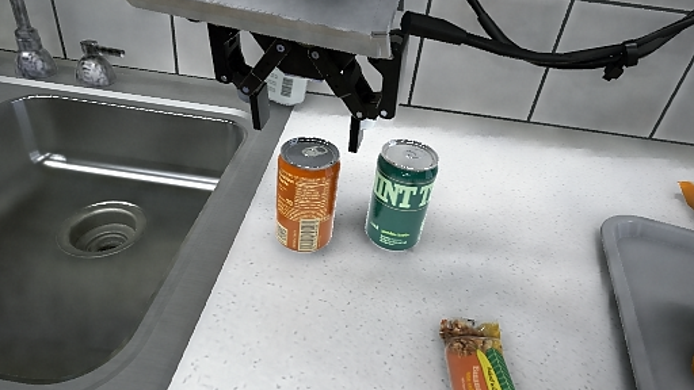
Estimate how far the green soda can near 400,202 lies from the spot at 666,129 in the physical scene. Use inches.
23.1
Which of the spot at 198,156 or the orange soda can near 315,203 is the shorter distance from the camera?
orange soda can near 315,203
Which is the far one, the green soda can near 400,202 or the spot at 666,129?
spot at 666,129
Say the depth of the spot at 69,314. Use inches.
19.6
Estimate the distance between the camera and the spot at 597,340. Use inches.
15.7
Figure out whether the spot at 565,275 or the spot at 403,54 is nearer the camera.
spot at 403,54
